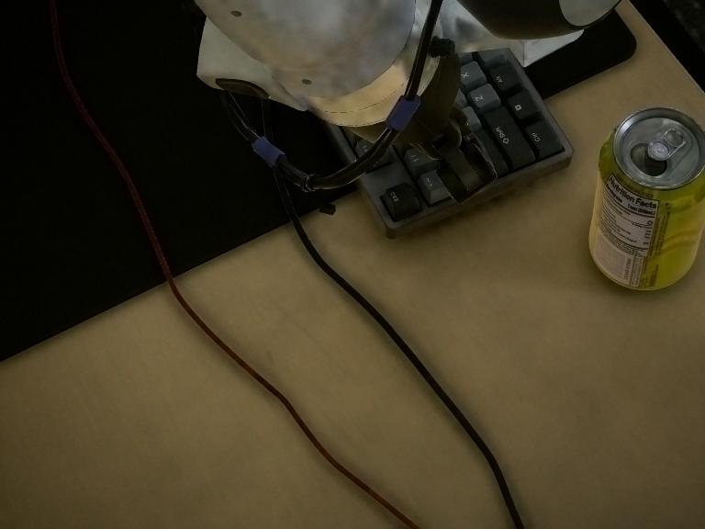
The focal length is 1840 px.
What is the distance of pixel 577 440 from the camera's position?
3.551 ft

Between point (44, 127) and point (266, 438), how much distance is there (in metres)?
0.264

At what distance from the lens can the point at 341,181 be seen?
0.941 m

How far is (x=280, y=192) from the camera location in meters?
1.157

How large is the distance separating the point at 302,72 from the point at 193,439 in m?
0.290

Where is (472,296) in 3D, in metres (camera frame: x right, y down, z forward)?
(0.074, 0.019, 1.128)

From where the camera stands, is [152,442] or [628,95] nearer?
[152,442]

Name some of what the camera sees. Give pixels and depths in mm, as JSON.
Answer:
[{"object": "yellow drink can", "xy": [654, 215], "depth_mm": 1029}, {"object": "red mouse cable", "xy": [141, 210], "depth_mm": 1156}, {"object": "keyboard cable", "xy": [345, 285], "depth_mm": 1129}]

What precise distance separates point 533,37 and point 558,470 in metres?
0.326

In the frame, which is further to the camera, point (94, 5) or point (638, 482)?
point (94, 5)

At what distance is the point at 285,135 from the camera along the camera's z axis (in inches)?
46.51

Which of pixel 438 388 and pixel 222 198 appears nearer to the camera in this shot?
pixel 438 388

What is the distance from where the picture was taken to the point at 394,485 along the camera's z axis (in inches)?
42.33

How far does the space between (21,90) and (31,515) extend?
0.293 meters

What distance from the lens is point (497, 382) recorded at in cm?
110.1

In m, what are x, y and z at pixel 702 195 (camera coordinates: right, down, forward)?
(0.197, -0.039, 1.030)

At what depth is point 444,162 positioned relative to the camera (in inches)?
42.34

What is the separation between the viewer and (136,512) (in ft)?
3.527
